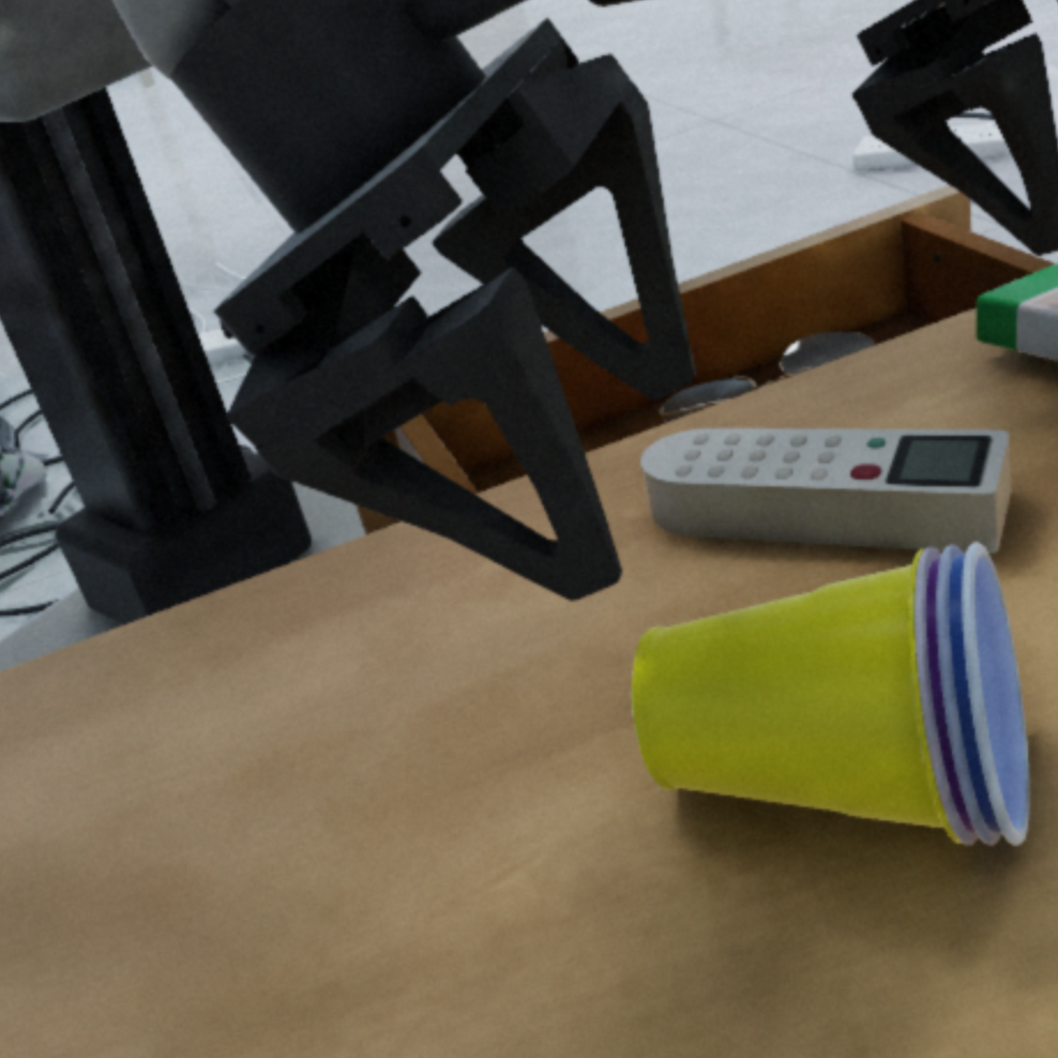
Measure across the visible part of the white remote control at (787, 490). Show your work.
True size ≈ 12.1 cm
Edges: (645, 490), (1011, 490)
Size in pixels = 1011 - 645 = 366 px
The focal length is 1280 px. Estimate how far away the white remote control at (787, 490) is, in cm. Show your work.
Depth = focal length * true size / size in pixels = 1280 * 12.1 / 366 = 42.3 cm
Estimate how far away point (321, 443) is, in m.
0.267
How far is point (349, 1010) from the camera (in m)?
0.336
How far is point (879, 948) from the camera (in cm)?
30.8
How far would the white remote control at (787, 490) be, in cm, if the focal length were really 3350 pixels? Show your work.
Depth = focal length * true size / size in pixels = 3350 * 12.1 / 366 = 110.8 cm
